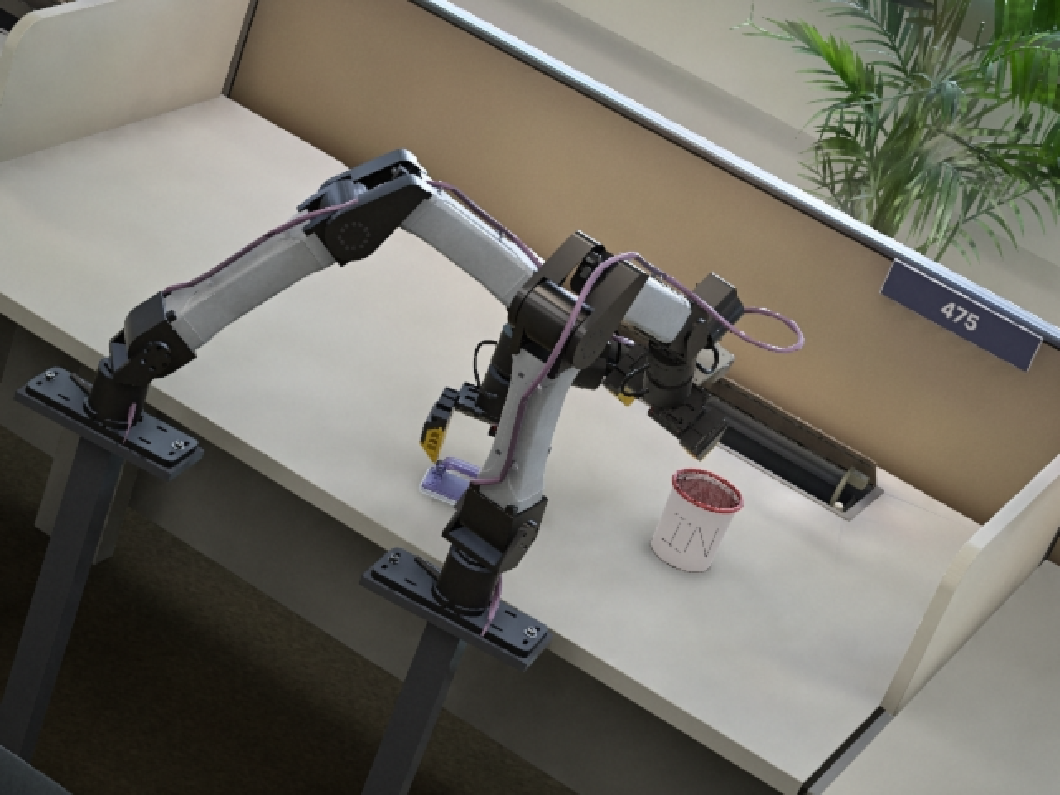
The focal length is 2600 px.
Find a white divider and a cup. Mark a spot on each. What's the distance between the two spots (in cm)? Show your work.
White divider: at (973, 592), depth ≈ 308.7 cm
Cup: at (696, 532), depth ≈ 312.7 cm
Offset across the image ≈ 33.4 cm
Depth offset = 312.7 - 308.7 = 4.0 cm
Straight-line distance = √(offset across the image² + depth offset²) = √(33.4² + 4.0²) = 33.6 cm
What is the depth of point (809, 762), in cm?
288.2
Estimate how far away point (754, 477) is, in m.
3.44
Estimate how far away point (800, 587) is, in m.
3.22
